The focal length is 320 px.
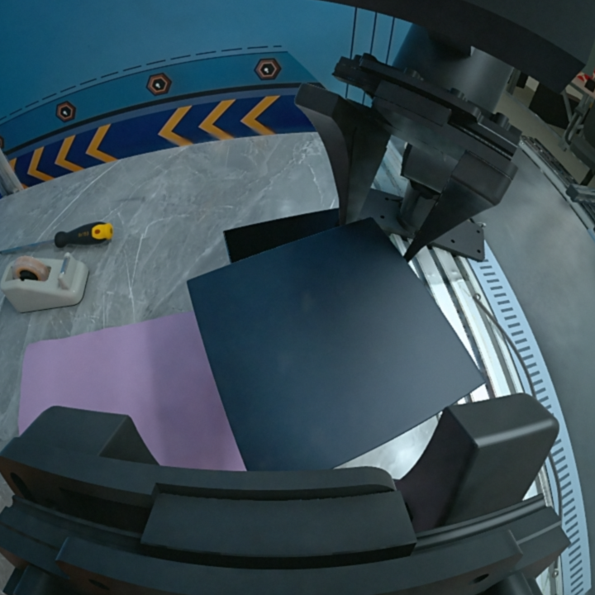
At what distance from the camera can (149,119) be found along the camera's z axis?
19.54 inches

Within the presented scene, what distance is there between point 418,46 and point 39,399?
16.45 inches

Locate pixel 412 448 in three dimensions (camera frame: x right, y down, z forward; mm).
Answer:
(106, 138, 257)

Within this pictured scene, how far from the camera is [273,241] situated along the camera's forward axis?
0.324 m

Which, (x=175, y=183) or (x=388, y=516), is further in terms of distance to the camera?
(x=175, y=183)

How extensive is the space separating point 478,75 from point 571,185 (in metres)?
0.654

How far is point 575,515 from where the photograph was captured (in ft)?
0.650

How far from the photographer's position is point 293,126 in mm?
579

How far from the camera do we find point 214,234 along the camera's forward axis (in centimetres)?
38.3

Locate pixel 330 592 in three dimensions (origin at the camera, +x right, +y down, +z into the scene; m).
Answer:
(0.003, 0.025, 0.019)

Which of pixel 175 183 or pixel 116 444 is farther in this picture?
pixel 175 183

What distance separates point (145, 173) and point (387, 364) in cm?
48.2

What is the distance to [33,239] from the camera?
0.379 meters

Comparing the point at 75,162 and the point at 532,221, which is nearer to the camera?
the point at 532,221

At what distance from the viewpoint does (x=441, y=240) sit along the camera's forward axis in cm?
38.2

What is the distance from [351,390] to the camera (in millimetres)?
147

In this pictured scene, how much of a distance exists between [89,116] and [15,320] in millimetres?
402

